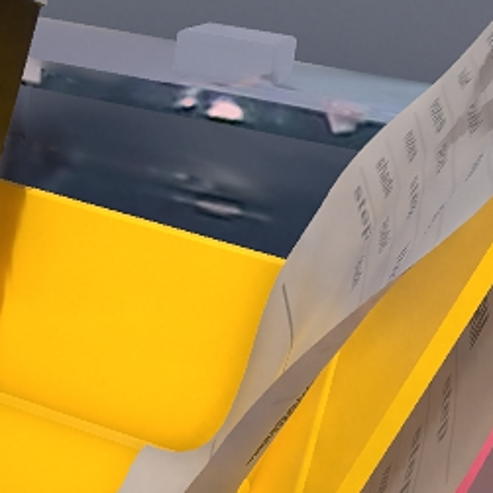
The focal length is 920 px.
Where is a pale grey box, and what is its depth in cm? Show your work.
Position in the image: (230, 59)
Edges: (176, 45), (292, 65)
Apparent span = sqrt((292 - 176)^2 + (65 - 45)^2) = 118 px
Physical span ≈ 19.7 cm
Depth = focal length * physical span / apparent span = 920 * 19.7 / 118 = 153.6 cm
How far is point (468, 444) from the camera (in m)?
0.13
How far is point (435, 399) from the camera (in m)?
0.18
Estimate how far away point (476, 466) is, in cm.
14.2
